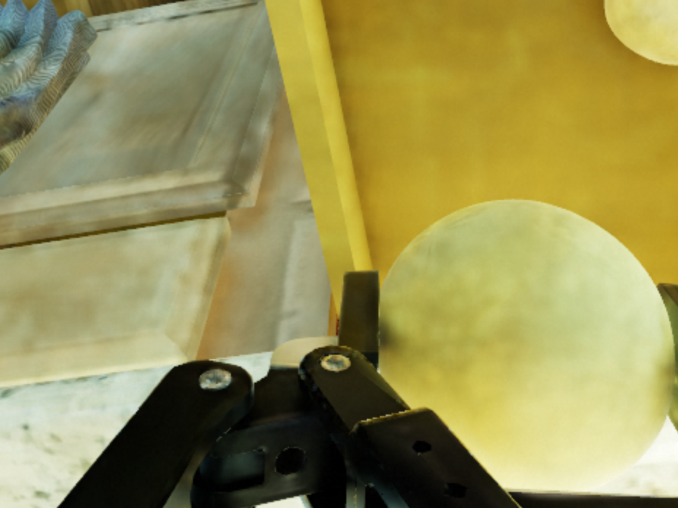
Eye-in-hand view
Pixel <178, 234> and pixel <253, 213>: how much farther off is the second one (centimetres)? -> 8.2 centimeters
How far does the camera sit from pixel <453, 240> (centimetres)? -> 14.1 centimeters
is pixel <164, 337> more distant from the lens than pixel <12, 149>
Yes or no? -> no
Range to pixel <332, 305> (centimetres)? -> 44.7 centimeters
Estimate how far pixel <164, 337> lies from pixel <22, 63> in the physical scene. Give it in centimetres. -> 35.1 centimeters
Give the 3D distance separating pixel <453, 240> and pixel <332, 305>. Give it in centimetres. -> 30.9 centimeters
